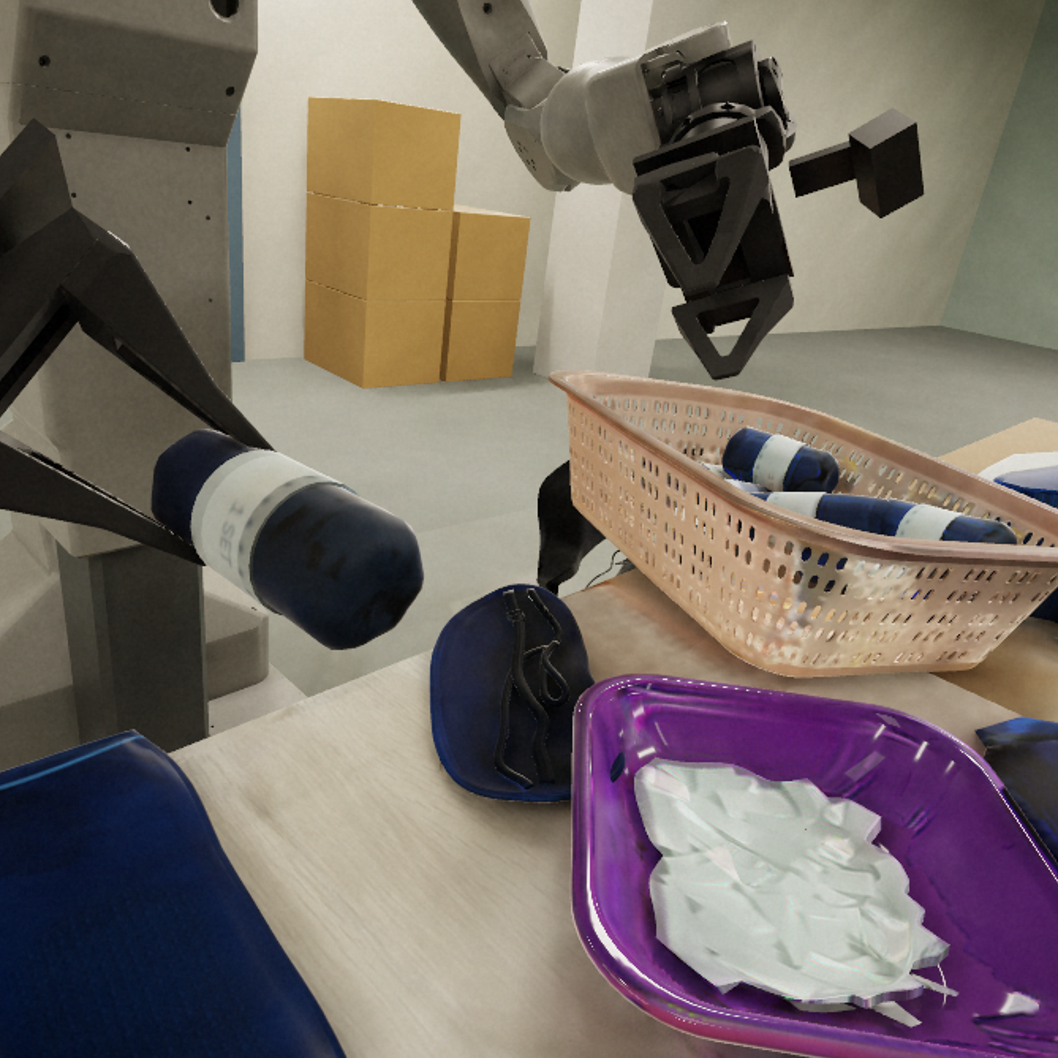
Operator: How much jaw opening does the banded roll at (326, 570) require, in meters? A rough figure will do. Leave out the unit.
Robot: 0.04
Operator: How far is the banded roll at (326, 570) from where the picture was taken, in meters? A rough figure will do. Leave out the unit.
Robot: 0.20
